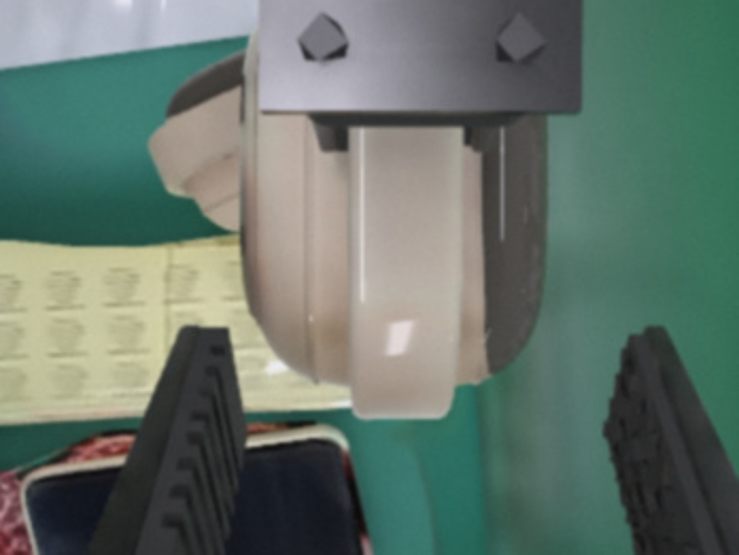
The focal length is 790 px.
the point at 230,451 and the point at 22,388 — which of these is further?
the point at 22,388

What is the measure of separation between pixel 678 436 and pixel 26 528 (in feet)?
1.315

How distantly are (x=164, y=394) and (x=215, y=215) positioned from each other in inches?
9.29

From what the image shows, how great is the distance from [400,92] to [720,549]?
62mm

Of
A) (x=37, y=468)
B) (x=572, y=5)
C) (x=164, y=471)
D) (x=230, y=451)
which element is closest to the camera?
(x=572, y=5)

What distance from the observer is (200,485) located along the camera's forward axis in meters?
0.101

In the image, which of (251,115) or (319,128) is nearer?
(319,128)

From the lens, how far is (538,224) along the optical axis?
183 millimetres

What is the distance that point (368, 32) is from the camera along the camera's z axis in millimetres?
66

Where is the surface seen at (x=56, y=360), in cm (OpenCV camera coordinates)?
(-14.9, 3.9, 38.1)

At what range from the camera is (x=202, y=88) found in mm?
327

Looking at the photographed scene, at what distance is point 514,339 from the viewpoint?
0.181 metres

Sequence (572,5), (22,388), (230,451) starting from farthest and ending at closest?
(22,388), (230,451), (572,5)

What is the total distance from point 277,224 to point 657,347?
0.095 m

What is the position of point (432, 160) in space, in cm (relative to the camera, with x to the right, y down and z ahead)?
(1.1, -2.0, 13.7)

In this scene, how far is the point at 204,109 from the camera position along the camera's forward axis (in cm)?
28.7

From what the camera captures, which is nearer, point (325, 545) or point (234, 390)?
point (234, 390)

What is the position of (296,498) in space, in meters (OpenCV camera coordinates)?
(-0.037, 0.112, 0.399)

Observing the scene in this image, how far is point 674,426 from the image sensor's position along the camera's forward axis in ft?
0.329

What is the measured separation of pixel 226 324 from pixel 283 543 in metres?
0.117

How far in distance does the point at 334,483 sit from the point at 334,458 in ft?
0.043

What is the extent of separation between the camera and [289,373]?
379 millimetres

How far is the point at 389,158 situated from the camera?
0.137 meters
